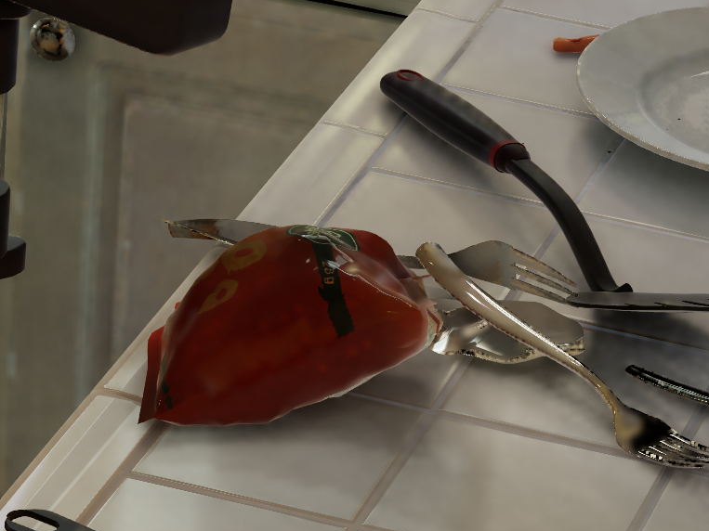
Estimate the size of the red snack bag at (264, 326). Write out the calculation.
True size: about 13.2 cm
Endpoints: (147, 369), (414, 272)
Size in pixels = sqrt((414 - 147)^2 + (369 - 272)^2) = 284 px
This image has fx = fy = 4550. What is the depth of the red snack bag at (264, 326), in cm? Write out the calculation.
Distance = focal length * true size / size in pixels = 4550 * 13.2 / 284 = 211.5 cm
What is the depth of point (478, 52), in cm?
239.2
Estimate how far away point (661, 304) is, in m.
2.093
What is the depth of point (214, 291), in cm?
200.6
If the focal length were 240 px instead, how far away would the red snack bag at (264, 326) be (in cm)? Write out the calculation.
Distance = focal length * true size / size in pixels = 240 * 13.2 / 284 = 11.2 cm
